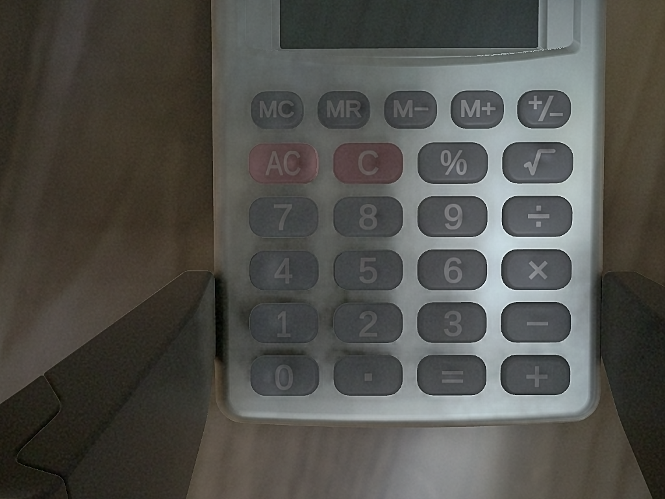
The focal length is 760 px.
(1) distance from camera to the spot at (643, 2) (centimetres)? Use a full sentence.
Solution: The spot at (643, 2) sits 14.2 cm from the camera.
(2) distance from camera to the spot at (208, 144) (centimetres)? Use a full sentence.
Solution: The spot at (208, 144) sits 14.4 cm from the camera.
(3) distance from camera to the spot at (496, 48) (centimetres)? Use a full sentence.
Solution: The spot at (496, 48) sits 11.0 cm from the camera.
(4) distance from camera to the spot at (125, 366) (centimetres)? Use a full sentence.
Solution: The spot at (125, 366) sits 8.1 cm from the camera.
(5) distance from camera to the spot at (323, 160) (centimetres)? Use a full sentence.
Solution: The spot at (323, 160) sits 11.0 cm from the camera.
